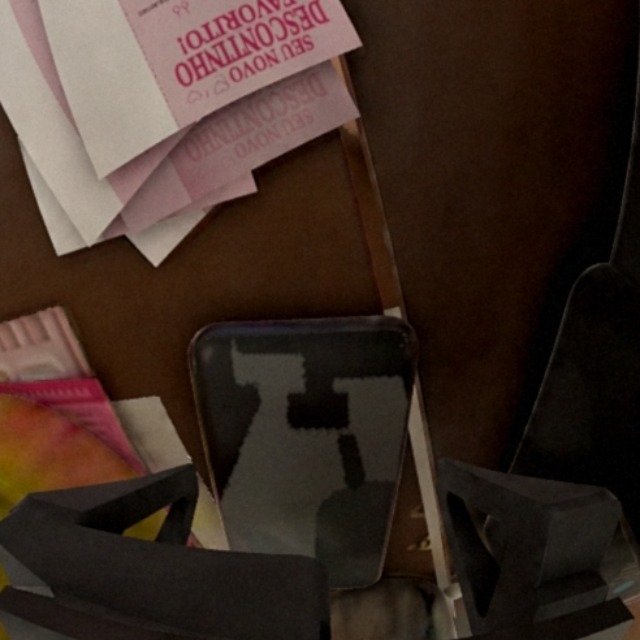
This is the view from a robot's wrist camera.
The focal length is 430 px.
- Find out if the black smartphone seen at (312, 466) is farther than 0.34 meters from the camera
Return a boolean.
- False
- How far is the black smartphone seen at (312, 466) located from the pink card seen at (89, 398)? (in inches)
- 3.6 inches
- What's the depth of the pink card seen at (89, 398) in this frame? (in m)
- 0.154 meters
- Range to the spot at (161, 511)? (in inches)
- 6.9 inches
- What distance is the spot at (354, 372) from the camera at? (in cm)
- 14.1 centimeters
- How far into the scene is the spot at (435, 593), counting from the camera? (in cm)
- 20.0 centimeters
